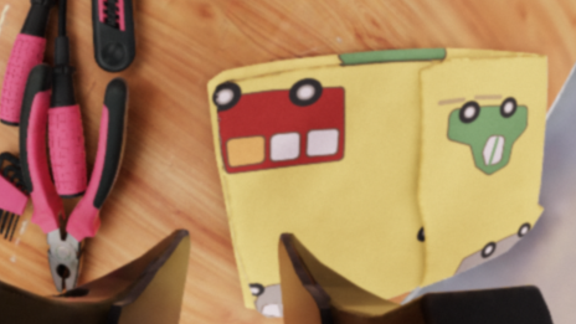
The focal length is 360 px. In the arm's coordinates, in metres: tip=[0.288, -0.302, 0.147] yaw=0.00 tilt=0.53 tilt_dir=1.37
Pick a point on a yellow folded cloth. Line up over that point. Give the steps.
Yellow folded cloth: pixel (360, 169)
Going straight down, the gripper lands at: (224, 171)
Offset right in the picture ~ 0.088 m
Offset up in the picture ~ 0.000 m
Picture right, in the arm's axes = (cos(yaw), sin(yaw)) = (cos(0.00), sin(0.00)) = (1.000, 0.000)
Picture up, in the arm's axes = (-sin(yaw), cos(yaw)) = (0.000, 1.000)
Move = offset right * picture right + offset up * picture up = 0.088 * (1.000, 0.000) + 0.000 * (0.000, 1.000) = (0.088, 0.000) m
New position = tip + move = (0.288, -0.302) + (0.088, 0.000) = (0.376, -0.302) m
Distance to move = sqrt(0.088**2 + 0.000**2) = 0.088 m
Lined up before the move (within 0.02 m)? 0.088 >= 0.02, so no
